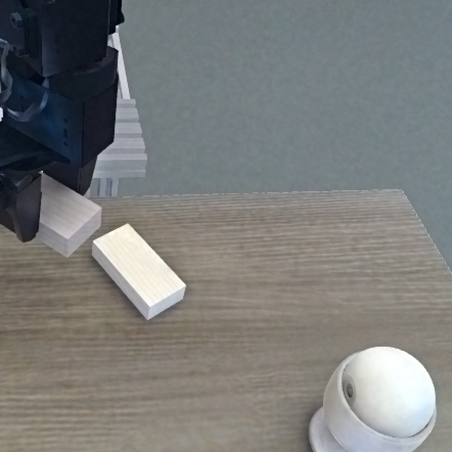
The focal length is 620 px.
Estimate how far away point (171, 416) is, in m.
0.339
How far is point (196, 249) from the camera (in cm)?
42.8
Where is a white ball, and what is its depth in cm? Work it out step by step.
Position in the image: (370, 393)
Edges: (360, 420), (419, 362)
Size in pixels = √((419 − 360)² + (420 − 362)²) = 83 px
Physical size ≈ 3.8 cm
Distance = focal length × physical size ÷ size in pixels = 620 × 3.8 ÷ 83 = 28.4 cm
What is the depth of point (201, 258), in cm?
42.2
